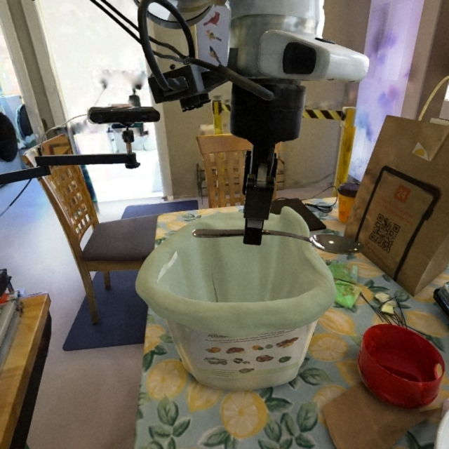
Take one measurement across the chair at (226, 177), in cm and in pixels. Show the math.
Real size ~ 34.4 cm
Edges: (223, 134), (229, 203)
Size in the image = sqrt((229 - 223)**2 + (203 - 134)**2) = 69 px
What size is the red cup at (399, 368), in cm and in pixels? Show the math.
Real size ~ 13.3 cm
Edges: (389, 404), (410, 330)
Size in the image = sqrt((410 - 389)**2 + (404 - 330)**2) = 77 px
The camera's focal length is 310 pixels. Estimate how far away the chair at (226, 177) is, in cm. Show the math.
Distance from the camera = focal length * real size / size in the image = 310 * 34.4 / 69 = 154.6 cm
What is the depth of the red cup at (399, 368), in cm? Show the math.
Distance from the camera = focal length * real size / size in the image = 310 * 13.3 / 77 = 53.5 cm
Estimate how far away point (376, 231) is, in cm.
82.8
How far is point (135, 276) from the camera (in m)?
2.095
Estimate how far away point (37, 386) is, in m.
0.600
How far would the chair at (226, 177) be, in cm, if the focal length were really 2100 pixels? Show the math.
Distance from the camera = focal length * real size / size in the image = 2100 * 34.4 / 69 = 1047.0 cm
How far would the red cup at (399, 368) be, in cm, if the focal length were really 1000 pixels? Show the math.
Distance from the camera = focal length * real size / size in the image = 1000 * 13.3 / 77 = 172.7 cm
